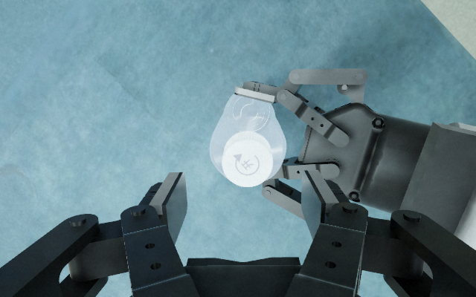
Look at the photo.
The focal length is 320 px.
The photo places point (89, 88) at a depth of 14 inches.
From the lens, point (274, 73) is about 14 inches away.
For the fingertips to be even with point (24, 12), the arm must advance 9 inches.
To bring the tool in line with point (274, 73), nudge it right.
In end-effector coordinates, the vertical delta from the gripper's pointing axis to point (24, 12) is 4 inches up.
Seen from the wrist camera, point (89, 88) is offset from the fingertips by 7 inches left.
Aligning the TCP with point (24, 12) requires a shift to the left.
